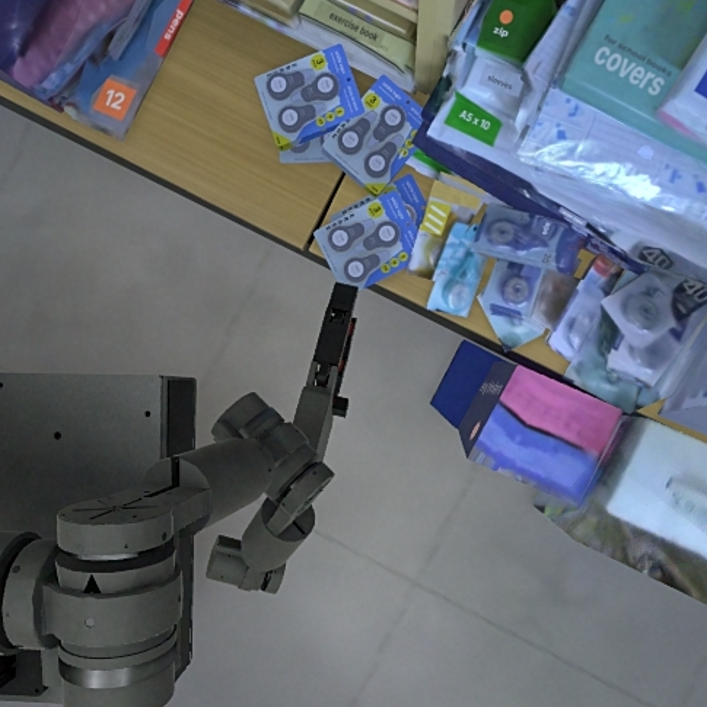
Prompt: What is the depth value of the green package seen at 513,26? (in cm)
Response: 97.9 cm.

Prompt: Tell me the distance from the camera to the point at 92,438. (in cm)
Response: 103.4 cm.

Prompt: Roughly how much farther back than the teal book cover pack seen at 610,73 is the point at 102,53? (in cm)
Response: 25.3 cm.

